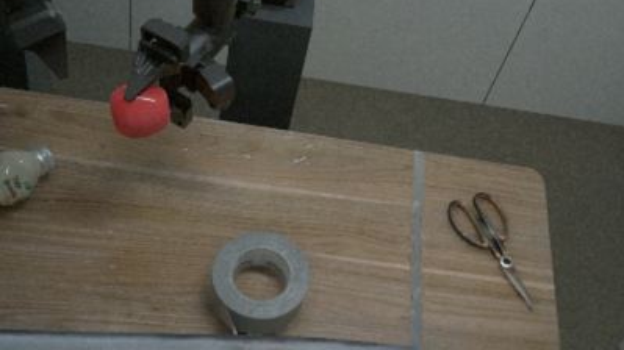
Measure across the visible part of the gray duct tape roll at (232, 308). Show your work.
Actual size ≈ 13.4 cm
Edge pixels: (209, 282), (309, 282)
Size in the image = 309 − 209 = 100 px
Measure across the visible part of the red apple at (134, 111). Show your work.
Actual size ≈ 7.2 cm
Edge pixels: (111, 111), (170, 111)
Size in the image = 170 − 111 = 59 px
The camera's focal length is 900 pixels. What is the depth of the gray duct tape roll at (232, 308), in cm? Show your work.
Depth = focal length × actual size / size in the image = 900 × 13.4 / 100 = 120.6 cm
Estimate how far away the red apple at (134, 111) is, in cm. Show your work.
Depth = focal length × actual size / size in the image = 900 × 7.2 / 59 = 109.8 cm
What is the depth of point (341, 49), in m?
2.564
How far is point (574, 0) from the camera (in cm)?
241.3
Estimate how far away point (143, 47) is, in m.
1.149
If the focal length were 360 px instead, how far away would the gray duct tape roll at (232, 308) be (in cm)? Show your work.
Depth = focal length × actual size / size in the image = 360 × 13.4 / 100 = 48.2 cm
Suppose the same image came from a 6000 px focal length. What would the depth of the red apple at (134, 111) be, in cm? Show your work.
Depth = focal length × actual size / size in the image = 6000 × 7.2 / 59 = 732.2 cm
